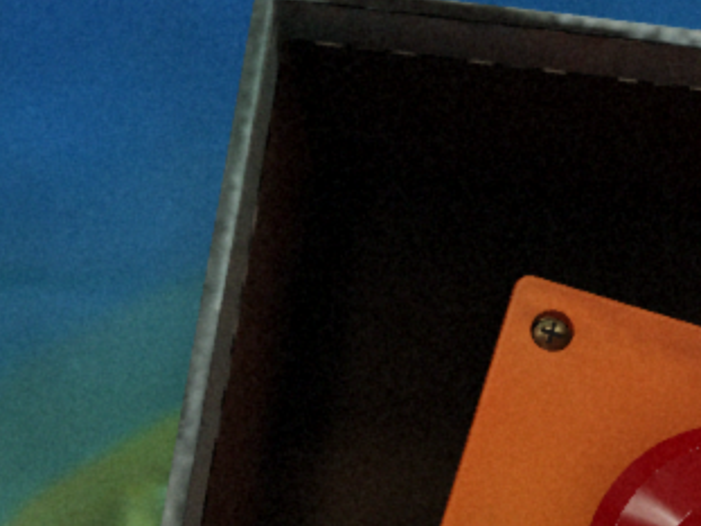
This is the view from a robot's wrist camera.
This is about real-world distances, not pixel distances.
**Question:** distance pixel (510,283) and pixel (668,520)
**Answer:** 10.5 cm

**Question:** distance pixel (34,44) and pixel (68,14)
**Answer:** 0.9 cm

**Question:** distance pixel (528,46) and pixel (197,217)
**Answer:** 9.2 cm

**Question:** Pixel (528,46) — depth?
**Answer:** 25.8 cm

**Question:** Which one is deeper in the image, pixel (668,520) or pixel (68,14)?
**Answer:** pixel (68,14)

